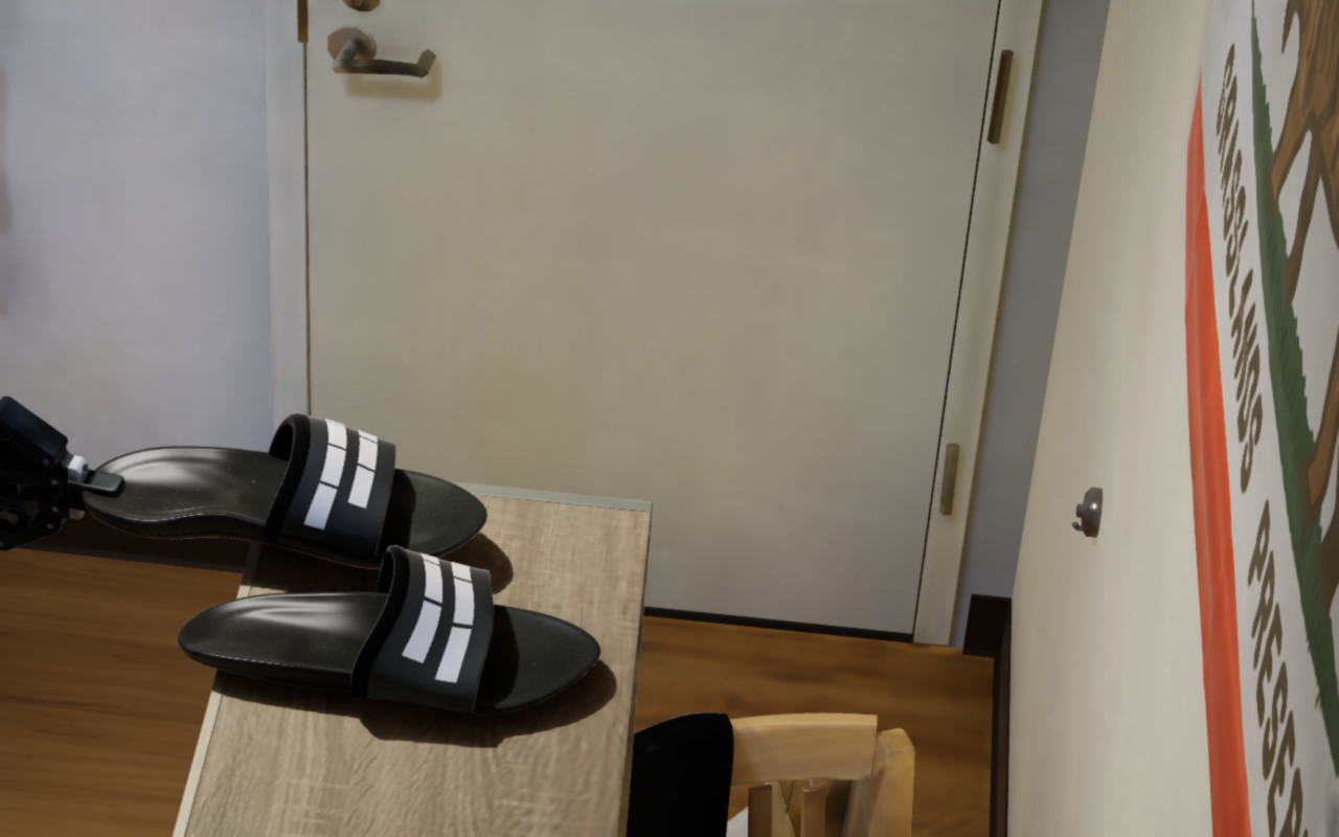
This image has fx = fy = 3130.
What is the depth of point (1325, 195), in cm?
194.9
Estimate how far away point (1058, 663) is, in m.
3.553
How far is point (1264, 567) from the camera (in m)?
2.002
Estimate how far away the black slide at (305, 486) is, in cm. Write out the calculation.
True size ≈ 28.5 cm
Edges: (111, 459), (486, 512)
Size in the image = √((486 - 111)² + (512 - 459)²) = 379 px
Depth = focal length × true size / size in the image = 3130 × 28.5 / 379 = 235.4 cm
